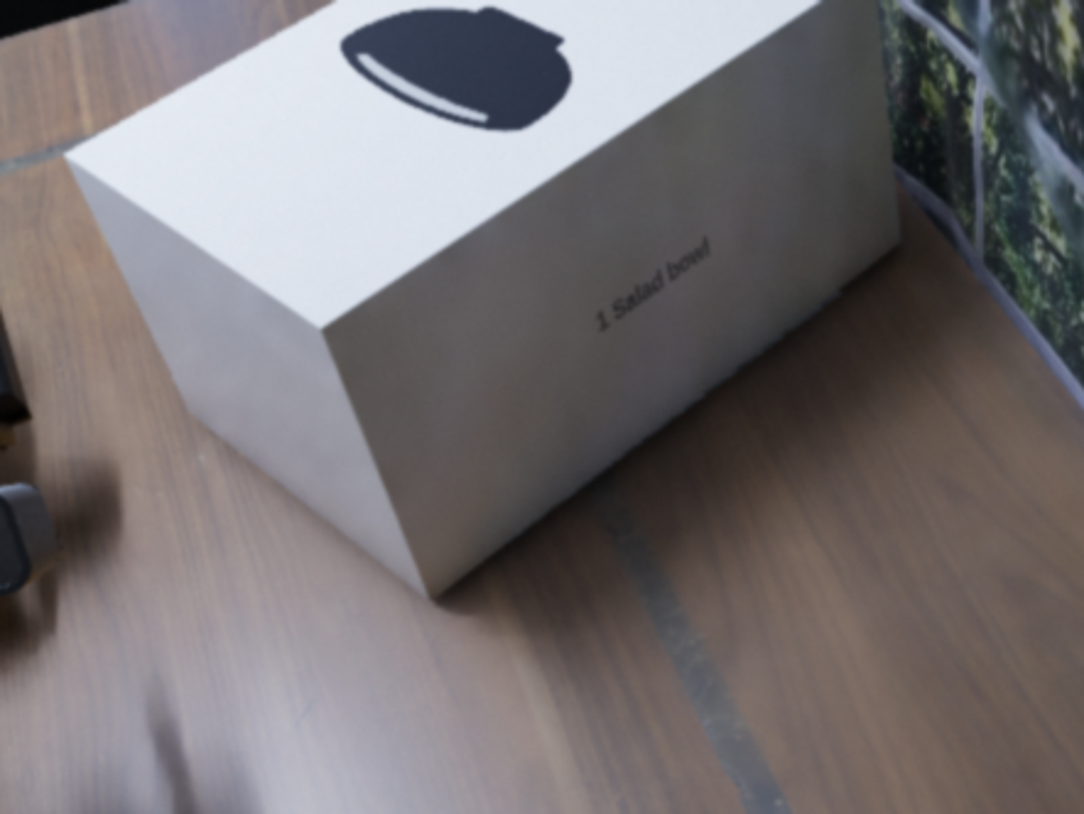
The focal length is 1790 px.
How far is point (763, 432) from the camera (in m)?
1.05
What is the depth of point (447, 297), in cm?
89.7
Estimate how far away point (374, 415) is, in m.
0.90
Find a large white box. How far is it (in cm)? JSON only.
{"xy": [337, 307], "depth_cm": 85.9}
